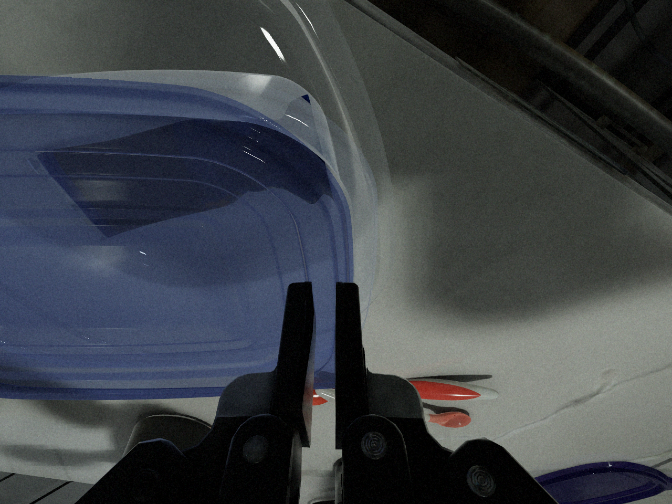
<question>Of the two, the point at (611, 16) and the point at (531, 400), which is closest to the camera?</question>
<answer>point at (531, 400)</answer>
<question>Of the two, the point at (647, 108) and the point at (398, 79), which is closest to the camera?</question>
<answer>point at (398, 79)</answer>
<question>Of the two, the point at (637, 64) and the point at (460, 412), which is closest to the camera?</question>
<answer>point at (460, 412)</answer>
<question>The point at (412, 153) is how far from the camera, in millimetres?</question>
<answer>167</answer>
<question>Next, the distance between the point at (611, 16) and the point at (531, 400). Answer in millimetres.</question>
<answer>1044</answer>
<question>Now find how far the point at (412, 153) is from the point at (647, 108). Answer in millimetres.</question>
<answer>195</answer>
